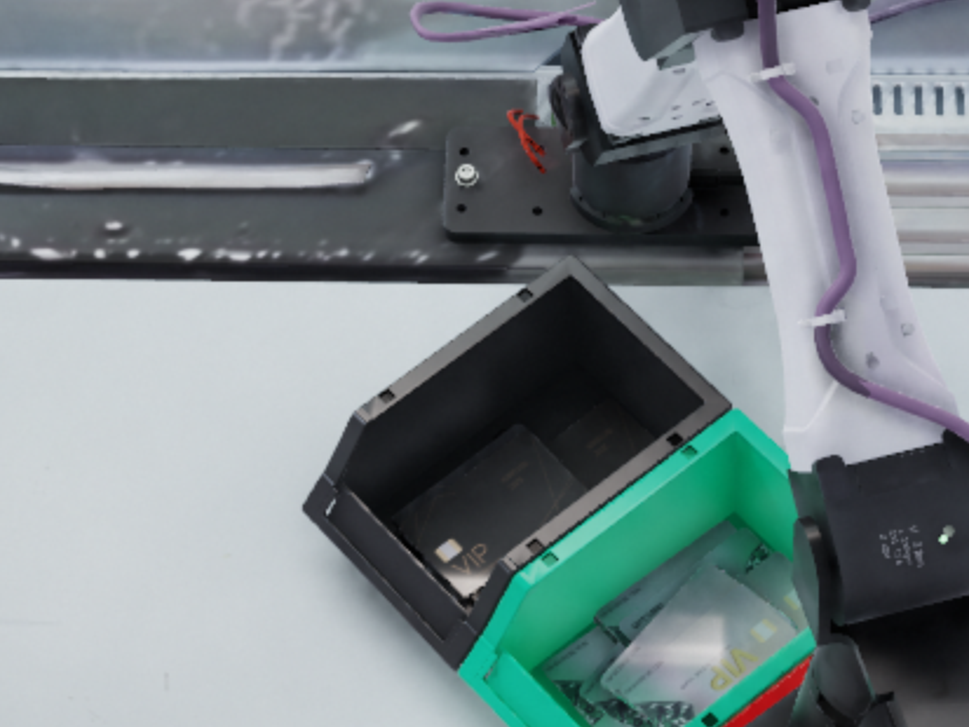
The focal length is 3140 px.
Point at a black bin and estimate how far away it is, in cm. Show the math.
Pixel: (557, 364)
Opposite edges: (366, 577), (640, 318)
Span in the image = sqrt((640 - 366)^2 + (577 - 318)^2) = 377 px
Physical span ≈ 18.6 cm
Depth = focal length * physical span / span in the image = 3140 * 18.6 / 377 = 154.9 cm
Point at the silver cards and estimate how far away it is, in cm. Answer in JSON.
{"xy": [590, 653], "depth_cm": 154.0}
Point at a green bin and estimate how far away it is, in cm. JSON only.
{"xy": [540, 596], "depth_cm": 149.1}
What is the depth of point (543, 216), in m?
1.665
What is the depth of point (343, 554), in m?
1.553
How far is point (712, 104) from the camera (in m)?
1.497
